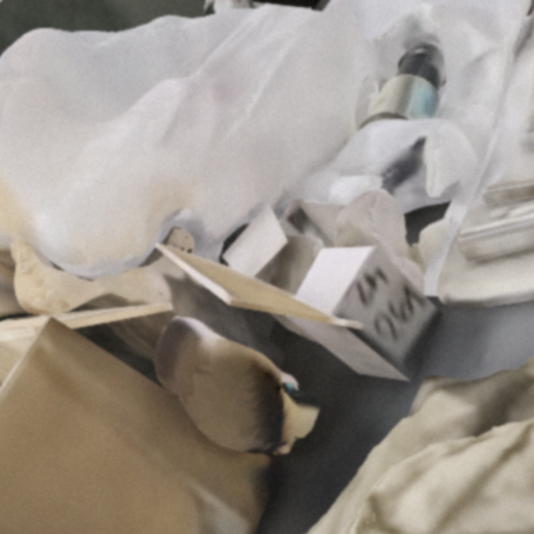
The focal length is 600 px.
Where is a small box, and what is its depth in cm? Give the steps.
Location: (365, 276)
Edges: (311, 266), (423, 354)
Size in the image = √((423 − 311)² + (354 − 266)²) = 142 px
Actual size ≈ 6.2 cm
Depth = focal length × actual size / size in the image = 600 × 6.2 / 142 = 26.2 cm
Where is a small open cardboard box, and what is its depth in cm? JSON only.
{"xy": [253, 291], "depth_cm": 23.0}
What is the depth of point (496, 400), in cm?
19.1
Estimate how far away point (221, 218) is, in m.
0.309
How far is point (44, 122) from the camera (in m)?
0.271
